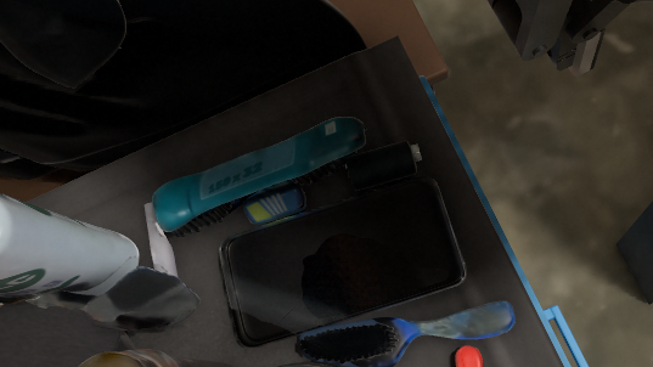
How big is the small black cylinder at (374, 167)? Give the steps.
True size ≈ 5.7 cm
Opposite edges: (348, 175), (420, 154)
Size in the image = sqrt((420 - 348)^2 + (175 - 154)^2) = 75 px
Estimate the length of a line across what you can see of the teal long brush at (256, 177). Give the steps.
True size ≈ 16.3 cm
Opposite edges: (155, 217), (364, 136)
Size in the image = sqrt((364 - 155)^2 + (217 - 136)^2) = 224 px
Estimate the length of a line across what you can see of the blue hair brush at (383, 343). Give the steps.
True size ≈ 14.8 cm
Opposite edges: (303, 354), (513, 326)
Size in the image = sqrt((513 - 303)^2 + (354 - 326)^2) = 212 px
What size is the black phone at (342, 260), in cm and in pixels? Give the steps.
True size ≈ 17.2 cm
Opposite edges: (228, 296), (452, 226)
Size in the image = sqrt((452 - 228)^2 + (296 - 226)^2) = 235 px
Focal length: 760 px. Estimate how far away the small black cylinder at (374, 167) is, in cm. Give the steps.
Depth = focal length * true size / size in the image = 760 * 5.7 / 75 = 57.8 cm
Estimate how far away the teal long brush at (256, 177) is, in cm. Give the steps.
Depth = focal length * true size / size in the image = 760 * 16.3 / 224 = 55.3 cm
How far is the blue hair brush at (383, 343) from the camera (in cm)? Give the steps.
Depth = focal length * true size / size in the image = 760 * 14.8 / 212 = 53.1 cm
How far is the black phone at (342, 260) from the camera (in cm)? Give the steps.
Depth = focal length * true size / size in the image = 760 * 17.2 / 235 = 55.6 cm
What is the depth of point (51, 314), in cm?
50.7
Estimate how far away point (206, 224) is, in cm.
58.5
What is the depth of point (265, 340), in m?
0.548
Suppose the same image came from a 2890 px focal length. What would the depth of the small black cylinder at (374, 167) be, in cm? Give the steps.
Depth = focal length * true size / size in the image = 2890 * 5.7 / 75 = 219.6 cm
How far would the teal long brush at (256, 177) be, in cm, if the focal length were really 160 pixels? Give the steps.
Depth = focal length * true size / size in the image = 160 * 16.3 / 224 = 11.6 cm
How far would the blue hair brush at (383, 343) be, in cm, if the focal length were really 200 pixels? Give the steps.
Depth = focal length * true size / size in the image = 200 * 14.8 / 212 = 14.0 cm
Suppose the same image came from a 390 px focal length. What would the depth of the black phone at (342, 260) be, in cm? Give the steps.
Depth = focal length * true size / size in the image = 390 * 17.2 / 235 = 28.5 cm
